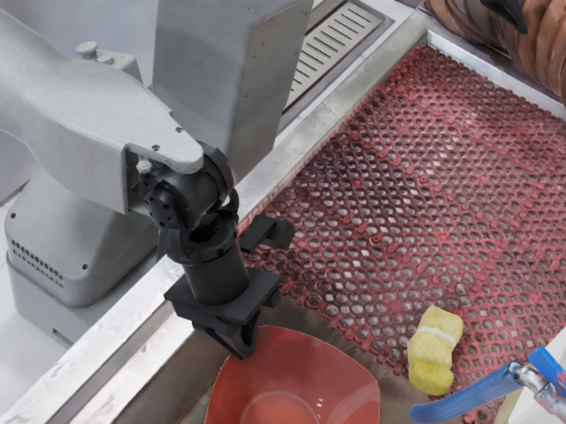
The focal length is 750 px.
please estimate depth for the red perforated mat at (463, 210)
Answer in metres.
1.051 meters
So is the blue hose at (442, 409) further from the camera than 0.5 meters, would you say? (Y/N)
Y
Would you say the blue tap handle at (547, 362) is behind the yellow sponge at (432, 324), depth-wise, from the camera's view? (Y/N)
N
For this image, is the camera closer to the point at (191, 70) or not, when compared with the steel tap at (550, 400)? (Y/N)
N
